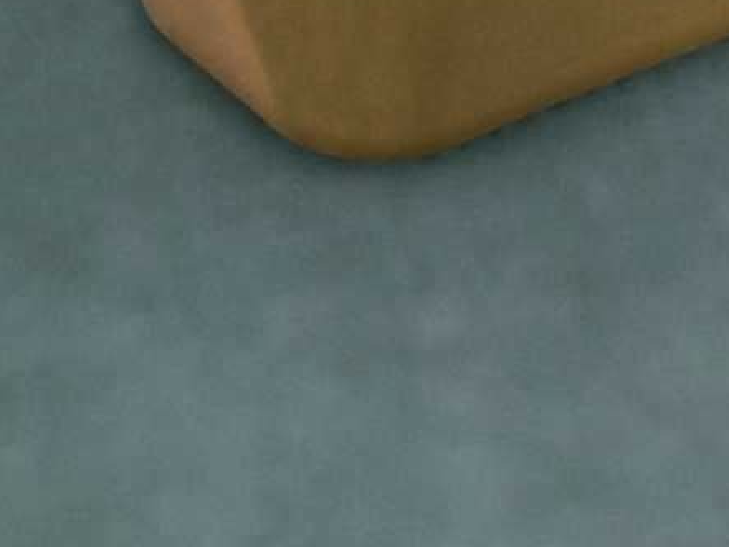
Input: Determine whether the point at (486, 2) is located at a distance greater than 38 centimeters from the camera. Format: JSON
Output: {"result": true}
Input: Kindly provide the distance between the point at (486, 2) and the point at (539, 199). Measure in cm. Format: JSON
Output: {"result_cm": 4.3}
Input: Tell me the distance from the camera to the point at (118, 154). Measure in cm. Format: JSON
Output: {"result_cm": 59.9}
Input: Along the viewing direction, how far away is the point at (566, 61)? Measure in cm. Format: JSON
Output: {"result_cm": 59.3}
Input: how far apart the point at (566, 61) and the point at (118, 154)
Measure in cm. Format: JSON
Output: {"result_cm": 9.2}
